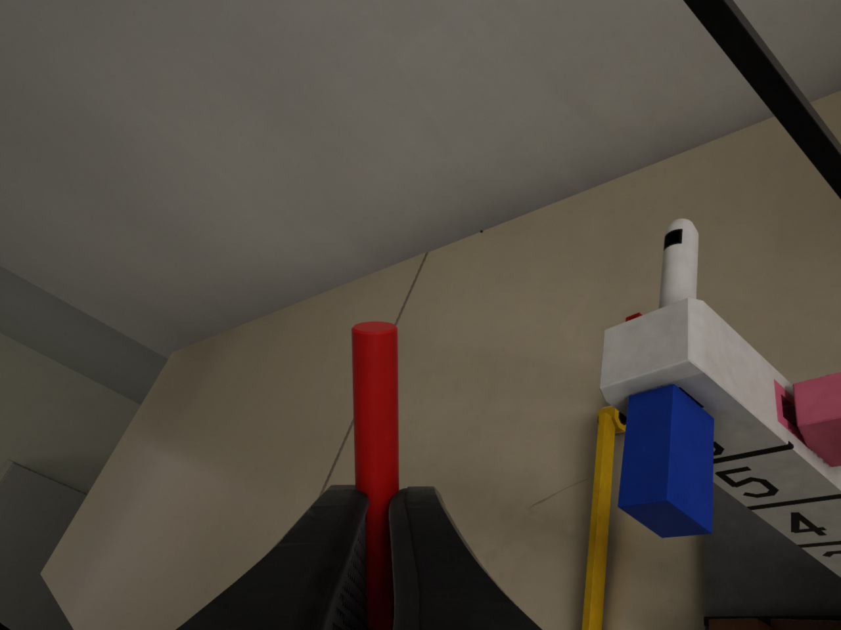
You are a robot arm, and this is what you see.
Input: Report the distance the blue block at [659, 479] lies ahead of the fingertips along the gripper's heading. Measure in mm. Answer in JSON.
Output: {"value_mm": 32}
